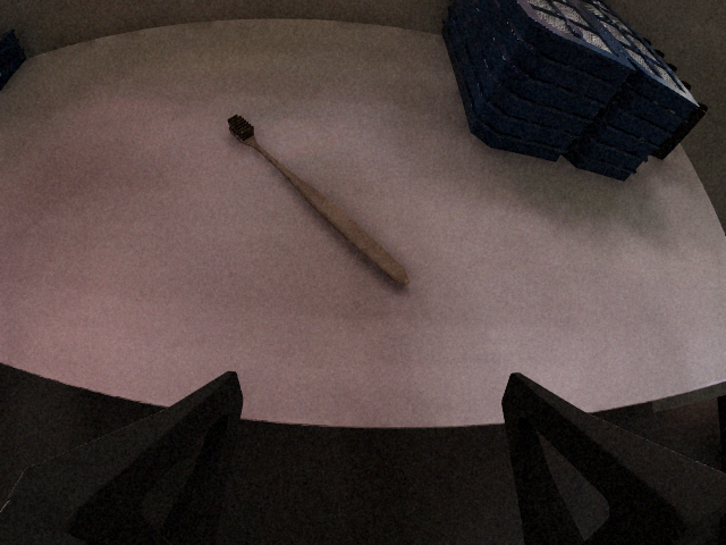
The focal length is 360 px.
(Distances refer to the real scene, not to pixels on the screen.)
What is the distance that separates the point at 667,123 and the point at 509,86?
15.1 centimetres

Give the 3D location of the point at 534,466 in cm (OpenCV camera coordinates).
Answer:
(5.0, 5.7, 8.6)

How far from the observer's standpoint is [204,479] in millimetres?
86

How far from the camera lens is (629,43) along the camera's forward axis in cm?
20.6

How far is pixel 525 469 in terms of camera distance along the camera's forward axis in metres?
0.09

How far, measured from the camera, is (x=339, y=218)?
0.681 feet

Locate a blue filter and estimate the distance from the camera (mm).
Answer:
(577, 32), 174 mm

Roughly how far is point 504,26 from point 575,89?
70 mm

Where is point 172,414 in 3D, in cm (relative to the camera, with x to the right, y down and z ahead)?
(-4.6, 3.4, 7.3)

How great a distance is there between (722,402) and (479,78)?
1.87 meters

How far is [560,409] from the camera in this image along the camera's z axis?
2.96 inches

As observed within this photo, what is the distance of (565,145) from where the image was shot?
0.818ft

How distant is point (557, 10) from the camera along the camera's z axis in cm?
19.2

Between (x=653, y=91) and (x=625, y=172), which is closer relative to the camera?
(x=653, y=91)

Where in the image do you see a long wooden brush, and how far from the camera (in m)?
[236, 122], 0.229 m

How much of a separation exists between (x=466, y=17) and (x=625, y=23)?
0.585 feet

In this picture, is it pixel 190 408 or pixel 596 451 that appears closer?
pixel 596 451

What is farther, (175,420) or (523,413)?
(523,413)

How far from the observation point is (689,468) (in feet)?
0.13
